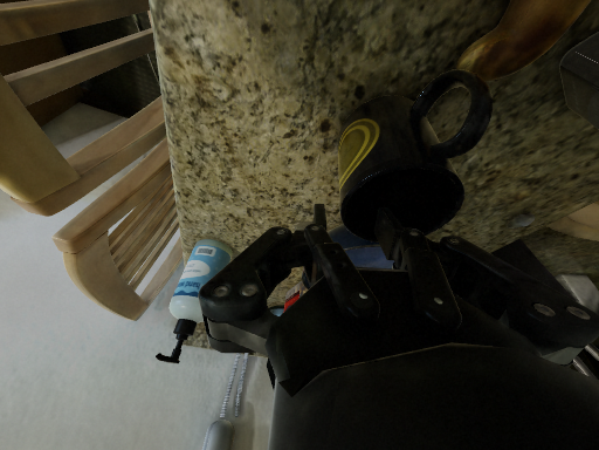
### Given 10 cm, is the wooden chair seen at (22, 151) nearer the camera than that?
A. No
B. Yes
A

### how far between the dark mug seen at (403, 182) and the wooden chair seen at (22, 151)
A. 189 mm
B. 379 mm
B

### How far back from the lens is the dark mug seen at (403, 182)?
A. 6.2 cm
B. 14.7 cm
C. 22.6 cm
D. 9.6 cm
C

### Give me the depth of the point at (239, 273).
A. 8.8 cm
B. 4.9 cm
A

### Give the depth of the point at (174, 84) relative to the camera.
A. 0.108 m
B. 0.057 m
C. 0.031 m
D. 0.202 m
D

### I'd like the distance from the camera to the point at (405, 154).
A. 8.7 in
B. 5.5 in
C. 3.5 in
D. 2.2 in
B

